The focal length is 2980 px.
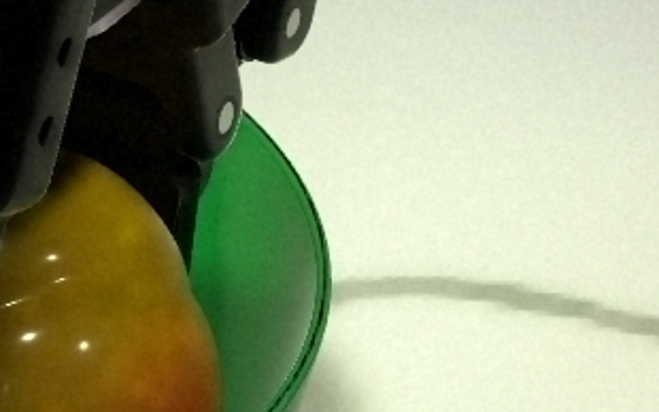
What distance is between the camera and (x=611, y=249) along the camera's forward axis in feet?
1.84

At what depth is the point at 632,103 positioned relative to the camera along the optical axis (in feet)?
2.00

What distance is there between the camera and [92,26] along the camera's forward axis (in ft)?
1.14

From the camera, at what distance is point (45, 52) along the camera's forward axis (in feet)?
1.05

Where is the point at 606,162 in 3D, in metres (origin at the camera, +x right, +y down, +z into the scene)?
(0.055, -0.009, 0.587)

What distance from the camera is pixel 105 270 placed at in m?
0.36

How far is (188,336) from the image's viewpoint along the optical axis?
0.37 m

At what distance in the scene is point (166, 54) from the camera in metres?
0.37

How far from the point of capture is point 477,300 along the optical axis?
0.54m

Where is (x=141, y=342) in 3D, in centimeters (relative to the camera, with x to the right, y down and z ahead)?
(-2.3, 1.6, 35.9)

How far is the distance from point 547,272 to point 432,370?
41 mm

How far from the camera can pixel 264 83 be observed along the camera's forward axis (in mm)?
599

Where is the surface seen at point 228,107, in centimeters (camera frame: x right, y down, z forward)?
(-1.3, -1.3, 38.7)

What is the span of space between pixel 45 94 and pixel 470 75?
0.29m
